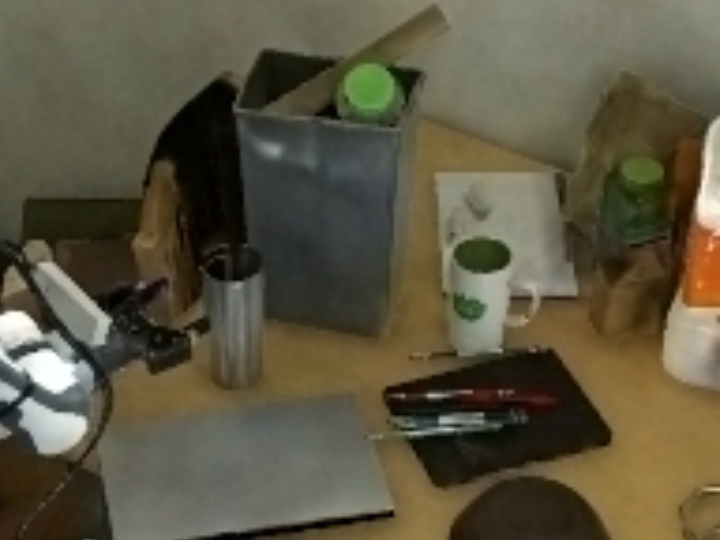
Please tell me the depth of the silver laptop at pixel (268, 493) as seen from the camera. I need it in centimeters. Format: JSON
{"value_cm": 231}
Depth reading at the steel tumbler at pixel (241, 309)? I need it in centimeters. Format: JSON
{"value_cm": 240}
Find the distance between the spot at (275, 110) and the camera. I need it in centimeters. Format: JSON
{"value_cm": 242}
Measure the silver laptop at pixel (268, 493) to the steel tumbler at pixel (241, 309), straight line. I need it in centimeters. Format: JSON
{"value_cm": 25}
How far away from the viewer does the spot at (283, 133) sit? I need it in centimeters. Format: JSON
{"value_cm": 238}
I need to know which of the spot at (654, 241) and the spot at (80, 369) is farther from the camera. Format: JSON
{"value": "spot at (654, 241)"}
